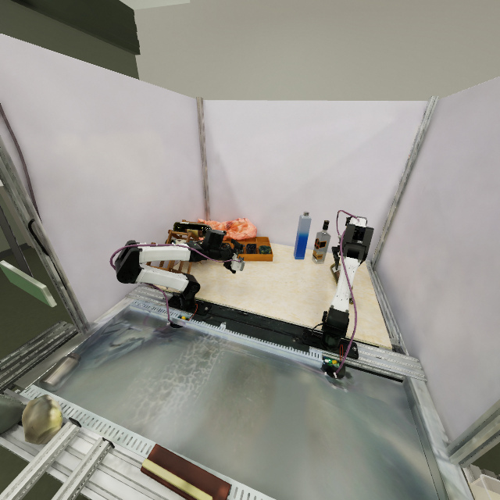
**Question:** Which is closer to the camera if you compare the blue square bottle at (301, 242) and the reddish-brown rectangular block at (200, 480)?
**Answer:** The reddish-brown rectangular block

**Question:** The reddish-brown rectangular block at (200, 480) and the blue square bottle at (301, 242): distance?
**Answer:** Approx. 108.3 centimeters

**Question:** Teleop here, how wide is the metallic flask at (48, 383) so I can set the jaws?
**Answer:** Approx. 6.0 centimeters

**Question:** Do you think the metallic flask at (48, 383) or the clear bottle at (318, 257) is closer to the camera?
**Answer:** The metallic flask

